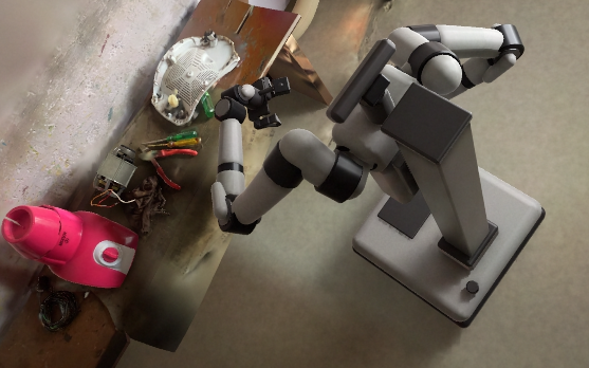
> How far into the scene is the white slotted plastic cover at pixel [188, 67], counting from the camera? Use meters.
2.11 m
> Compute the depth of point [520, 237] in camera coordinates. Use meters.
2.01 m
> Estimate depth: the electric motor at pixel [109, 168]. Use meters.
2.03 m
